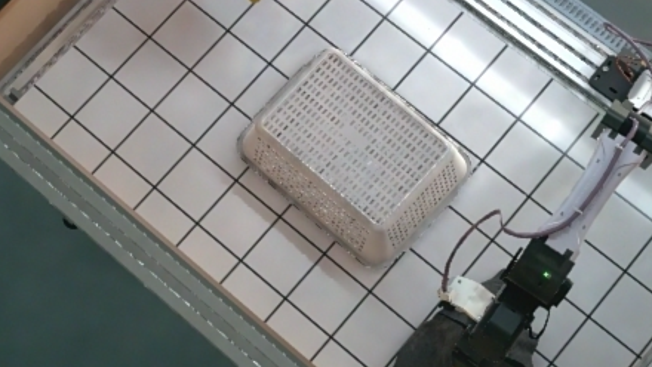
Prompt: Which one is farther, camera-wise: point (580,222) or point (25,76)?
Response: Point (25,76).

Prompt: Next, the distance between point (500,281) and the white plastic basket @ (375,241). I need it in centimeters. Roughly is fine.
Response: 22 cm.

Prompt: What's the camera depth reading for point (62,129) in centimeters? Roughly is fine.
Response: 186 cm.

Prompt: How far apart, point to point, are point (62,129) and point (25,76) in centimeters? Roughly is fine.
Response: 16 cm.

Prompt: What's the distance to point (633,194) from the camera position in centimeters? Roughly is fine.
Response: 181 cm.

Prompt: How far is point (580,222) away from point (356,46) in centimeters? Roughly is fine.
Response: 63 cm.

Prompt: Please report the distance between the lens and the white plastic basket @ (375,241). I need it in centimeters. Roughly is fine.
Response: 172 cm.

